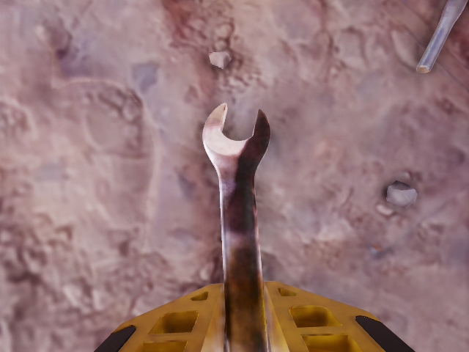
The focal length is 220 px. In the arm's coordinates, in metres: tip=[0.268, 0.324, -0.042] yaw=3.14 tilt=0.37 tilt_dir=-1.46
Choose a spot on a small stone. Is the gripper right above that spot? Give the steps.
Small stone: pixel (400, 191)
Going straight down, the gripper lands at: (245, 272)
Offset right in the image: about 0.076 m
Offset up in the image: about 0.036 m
Image right, in the arm's axes = (cos(yaw), sin(yaw)) = (cos(3.14), sin(3.14)) = (-1.000, 0.002)
Image up, in the arm's axes = (-sin(yaw), cos(yaw)) = (-0.002, -1.000)
Move = offset right * image right + offset up * image up = 0.076 * (-1.000, 0.002) + 0.036 * (-0.002, -1.000) = (-0.076, -0.036) m
Target = tip + move = (0.268, 0.324) + (-0.076, -0.036) = (0.192, 0.288) m
Length of the move = sqrt((-0.076)^2 + (-0.036)^2) = 0.084 m
Lined up (within 0.02 m)? 0.084 >= 0.02, so no
